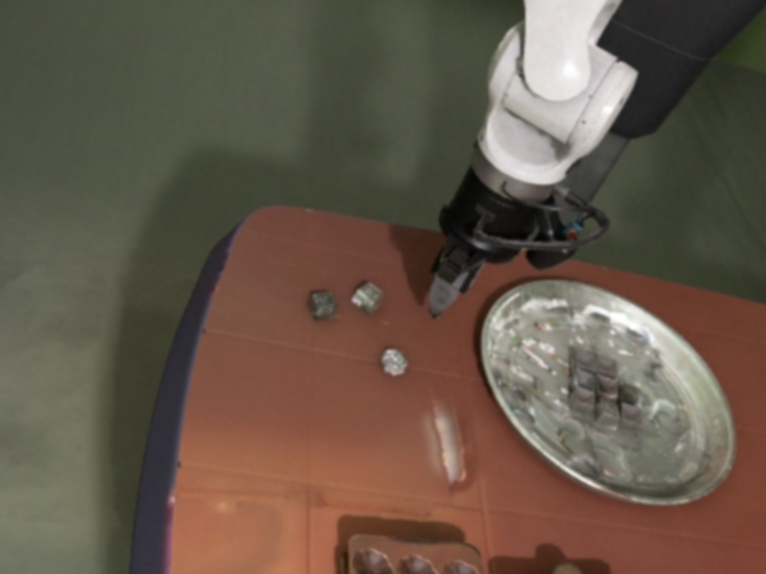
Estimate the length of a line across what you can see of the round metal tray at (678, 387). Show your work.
Real span ≈ 28.8 cm
Opposite edges: (487, 313), (727, 474)
Span in the image = √((727 − 487)² + (474 − 313)²) = 289 px
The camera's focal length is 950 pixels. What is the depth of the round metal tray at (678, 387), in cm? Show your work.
Distance = focal length × real span / span in the image = 950 × 28.8 / 289 = 94.7 cm
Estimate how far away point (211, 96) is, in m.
2.429
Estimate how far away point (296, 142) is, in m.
2.425
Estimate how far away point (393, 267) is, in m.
1.011
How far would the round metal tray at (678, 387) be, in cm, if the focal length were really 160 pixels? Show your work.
Distance = focal length × real span / span in the image = 160 × 28.8 / 289 = 15.9 cm
